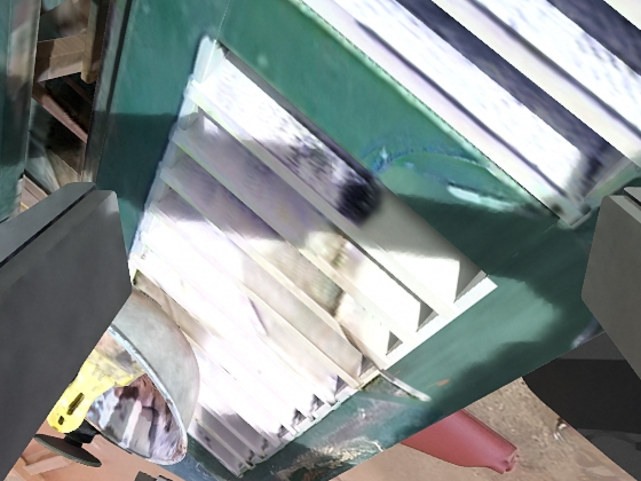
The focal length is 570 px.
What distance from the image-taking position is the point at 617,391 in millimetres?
866

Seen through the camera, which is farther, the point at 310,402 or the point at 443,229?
the point at 310,402

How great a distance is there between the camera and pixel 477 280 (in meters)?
0.33

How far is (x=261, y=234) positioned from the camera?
0.41m

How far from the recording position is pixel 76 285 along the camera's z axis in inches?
2.86

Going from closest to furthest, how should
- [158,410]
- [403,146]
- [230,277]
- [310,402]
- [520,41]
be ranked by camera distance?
1. [520,41]
2. [403,146]
3. [230,277]
4. [310,402]
5. [158,410]

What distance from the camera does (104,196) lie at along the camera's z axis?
82mm

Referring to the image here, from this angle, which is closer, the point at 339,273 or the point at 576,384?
the point at 339,273

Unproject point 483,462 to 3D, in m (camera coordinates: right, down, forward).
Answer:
(0.500, 0.679, 1.731)

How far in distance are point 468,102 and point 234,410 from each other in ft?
1.43

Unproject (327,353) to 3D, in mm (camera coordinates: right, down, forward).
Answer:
(6, 87, 439)

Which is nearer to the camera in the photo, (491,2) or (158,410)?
(491,2)

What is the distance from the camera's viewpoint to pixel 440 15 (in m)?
0.28

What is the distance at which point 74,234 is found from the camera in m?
0.07

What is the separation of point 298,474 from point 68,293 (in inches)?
22.05

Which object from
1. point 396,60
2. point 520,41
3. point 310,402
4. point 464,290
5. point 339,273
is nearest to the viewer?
point 520,41

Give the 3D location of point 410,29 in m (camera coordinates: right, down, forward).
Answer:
(0.043, -0.101, 0.276)

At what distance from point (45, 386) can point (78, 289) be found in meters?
0.01

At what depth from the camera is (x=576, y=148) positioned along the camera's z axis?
0.882 feet

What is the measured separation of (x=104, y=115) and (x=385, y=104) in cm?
29.7

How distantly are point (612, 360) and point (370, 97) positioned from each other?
721 millimetres

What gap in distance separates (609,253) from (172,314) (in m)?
0.50

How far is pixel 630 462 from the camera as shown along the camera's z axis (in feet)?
3.08
